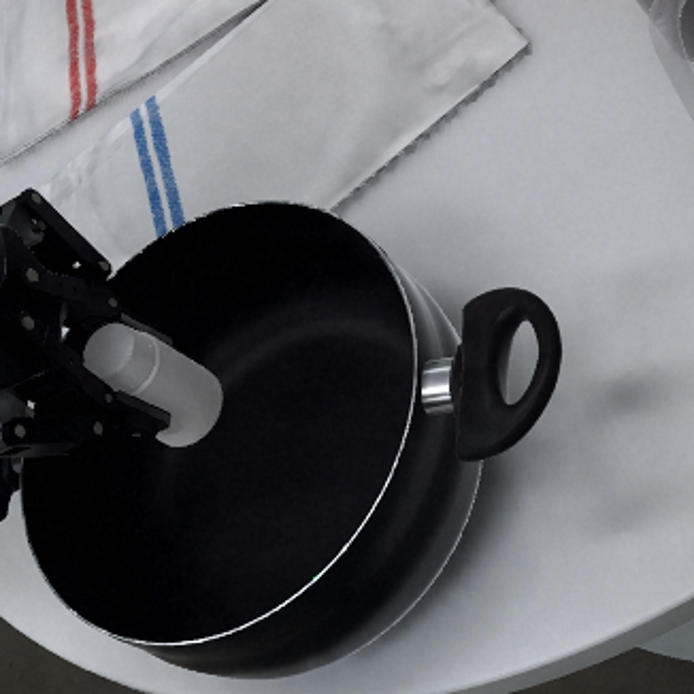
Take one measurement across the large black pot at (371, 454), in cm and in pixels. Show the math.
Physical size ≈ 25.0 cm
Edges: (101, 632), (360, 230)
Apparent size = √((360 - 101)² + (632 - 230)²) = 478 px
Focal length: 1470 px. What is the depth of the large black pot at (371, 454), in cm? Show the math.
Depth = focal length × physical size / apparent size = 1470 × 25.0 / 478 = 76.9 cm
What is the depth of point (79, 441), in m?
0.659
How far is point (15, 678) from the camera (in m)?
1.828
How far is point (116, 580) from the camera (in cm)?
82.3
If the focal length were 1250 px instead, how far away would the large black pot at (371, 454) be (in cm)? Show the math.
Depth = focal length × physical size / apparent size = 1250 × 25.0 / 478 = 65.4 cm
